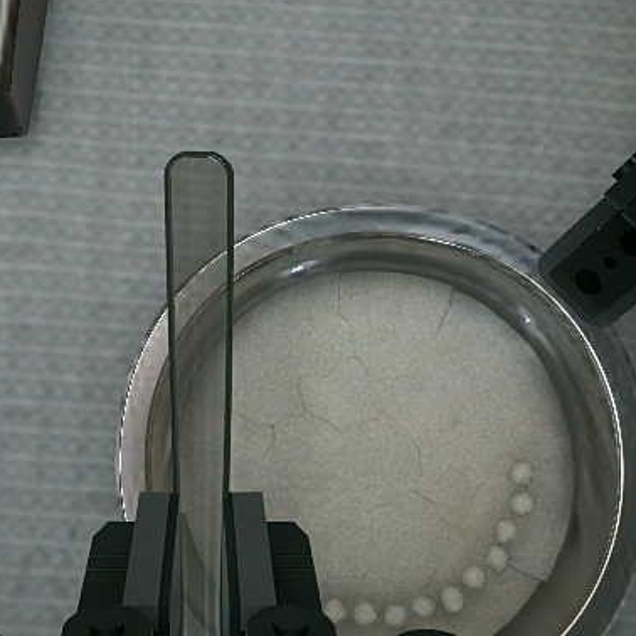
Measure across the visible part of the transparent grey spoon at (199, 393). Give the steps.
Physical span: about 1.0 cm
Edge pixels: (169, 393), (232, 393)
Span in the image = 232 - 169 = 63 px
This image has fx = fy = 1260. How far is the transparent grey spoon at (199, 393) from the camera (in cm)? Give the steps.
Distance = focal length * physical span / span in the image = 1260 * 1.0 / 63 = 20.0 cm
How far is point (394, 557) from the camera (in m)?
0.337
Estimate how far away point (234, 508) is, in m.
0.202
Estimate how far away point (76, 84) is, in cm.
38.3
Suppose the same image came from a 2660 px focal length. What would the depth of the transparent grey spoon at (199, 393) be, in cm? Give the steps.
Distance = focal length * physical span / span in the image = 2660 * 1.0 / 63 = 42.2 cm
